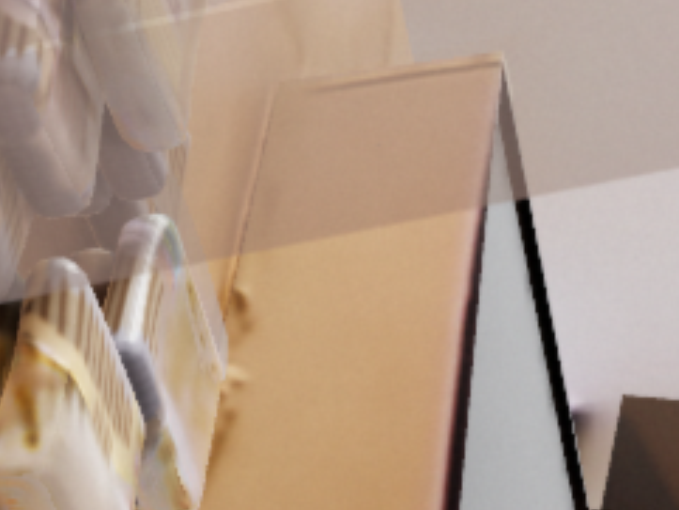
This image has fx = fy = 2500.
(1) Between point (x=291, y=387) and point (x=7, y=432), which is nearer the lens?
Solution: Point (x=7, y=432)
(2) camera to point (x=393, y=362) distance pls
Solution: Approximately 803 millimeters
(3) I'd like the distance from the camera to point (x=626, y=438).
Solution: Approximately 1137 millimeters
(4) Distance between point (x=291, y=387) and point (x=626, y=438) please
Solution: Approximately 367 millimeters
(5) how far is point (x=325, y=486) from point (x=7, y=432) in real life
Solution: Approximately 215 millimeters
(6) Say the depth of point (x=325, y=486).
Solution: Approximately 756 millimeters
(7) What is the depth value of point (x=300, y=347)?
Solution: Approximately 820 millimeters
